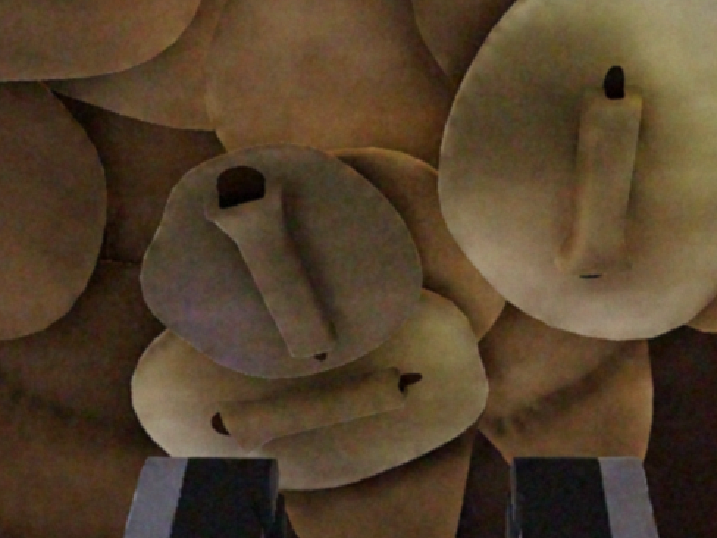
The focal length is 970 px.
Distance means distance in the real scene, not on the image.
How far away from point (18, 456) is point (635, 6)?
177 millimetres

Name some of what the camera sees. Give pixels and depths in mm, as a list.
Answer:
- small greyish slice [288, 281]: 189 mm

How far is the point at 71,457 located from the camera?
0.812ft

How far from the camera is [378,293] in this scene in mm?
197

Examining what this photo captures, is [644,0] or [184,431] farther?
[184,431]

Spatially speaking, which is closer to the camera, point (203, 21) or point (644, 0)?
point (644, 0)

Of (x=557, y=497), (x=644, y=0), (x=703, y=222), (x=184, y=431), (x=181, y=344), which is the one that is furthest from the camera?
(x=184, y=431)

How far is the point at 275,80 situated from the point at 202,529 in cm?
11.6

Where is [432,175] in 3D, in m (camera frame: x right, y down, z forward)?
(0.015, -0.018, 0.189)

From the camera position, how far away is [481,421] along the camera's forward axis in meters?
0.243

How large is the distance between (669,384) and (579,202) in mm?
63

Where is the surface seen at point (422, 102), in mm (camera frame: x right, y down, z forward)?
(13, -35, 200)

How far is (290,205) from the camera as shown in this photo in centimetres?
18.3

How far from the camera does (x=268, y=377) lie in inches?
8.32

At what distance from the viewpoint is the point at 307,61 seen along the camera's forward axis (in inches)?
7.73

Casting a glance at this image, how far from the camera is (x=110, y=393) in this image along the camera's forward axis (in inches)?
9.82

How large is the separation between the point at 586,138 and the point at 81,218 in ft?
0.372

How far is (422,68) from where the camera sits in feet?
0.639
